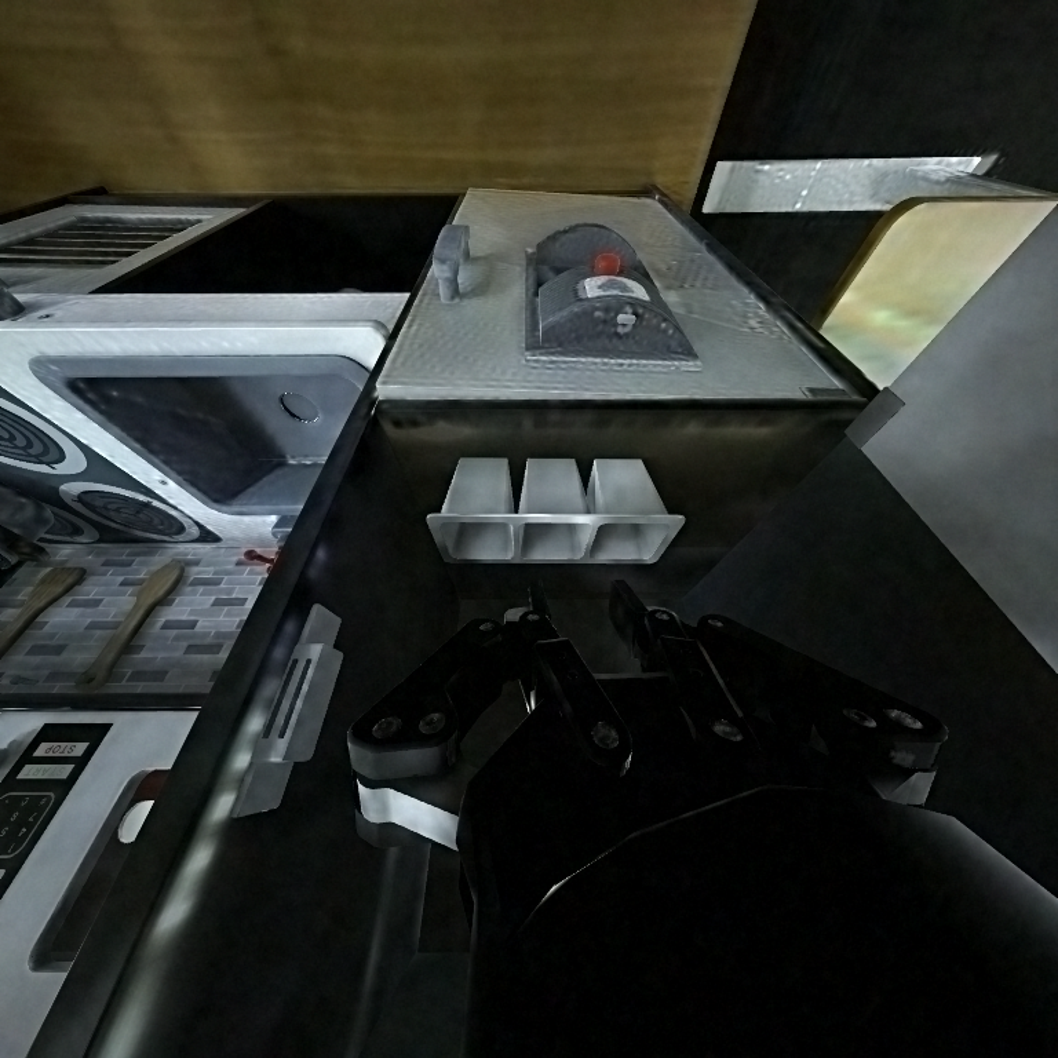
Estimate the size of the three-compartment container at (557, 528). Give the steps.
True size ≈ 12.2 cm
Edge pixels: (440, 510), (666, 510)
Size in the image = 666 - 440 = 226 px
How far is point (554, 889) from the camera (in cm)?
3.8
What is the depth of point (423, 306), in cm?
23.5
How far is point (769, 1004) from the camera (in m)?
0.023
